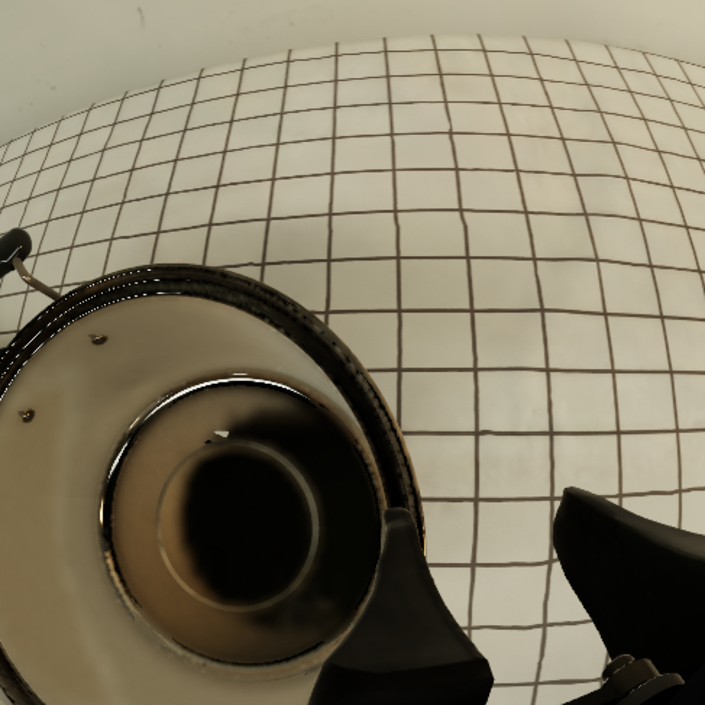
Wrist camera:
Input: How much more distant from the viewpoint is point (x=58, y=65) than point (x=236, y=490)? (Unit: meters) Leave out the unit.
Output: 0.085
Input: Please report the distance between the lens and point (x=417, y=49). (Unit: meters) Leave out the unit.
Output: 0.372
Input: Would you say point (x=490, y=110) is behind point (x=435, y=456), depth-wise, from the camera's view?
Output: yes
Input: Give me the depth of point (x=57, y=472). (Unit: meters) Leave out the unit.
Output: 0.229
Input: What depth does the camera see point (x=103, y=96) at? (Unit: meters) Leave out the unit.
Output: 0.412
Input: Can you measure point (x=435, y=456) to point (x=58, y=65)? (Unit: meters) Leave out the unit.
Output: 0.528
